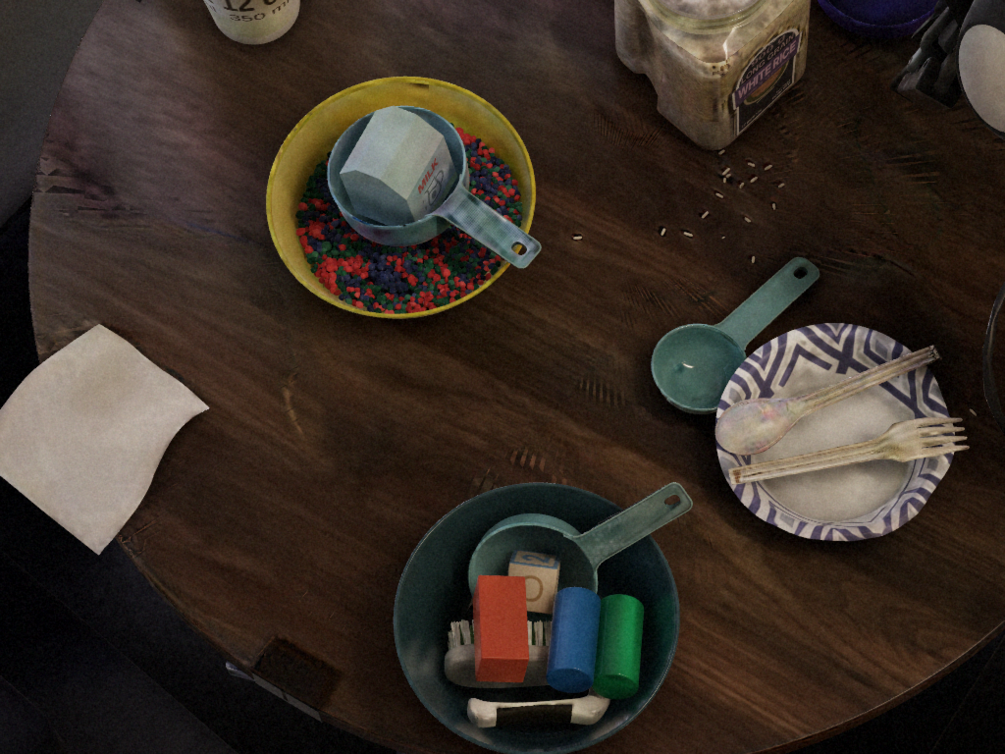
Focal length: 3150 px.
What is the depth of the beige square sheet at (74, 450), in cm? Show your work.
True span ~ 12.1 cm
Endpoints: (33, 503), (148, 358)
Span in the image = sqrt((148 - 33)**2 + (503 - 358)**2) = 185 px
Depth = focal length * true span / span in the image = 3150 * 12.1 / 185 = 206.0 cm
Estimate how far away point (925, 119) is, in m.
2.126
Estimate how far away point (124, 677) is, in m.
2.691
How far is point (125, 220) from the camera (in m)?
2.126
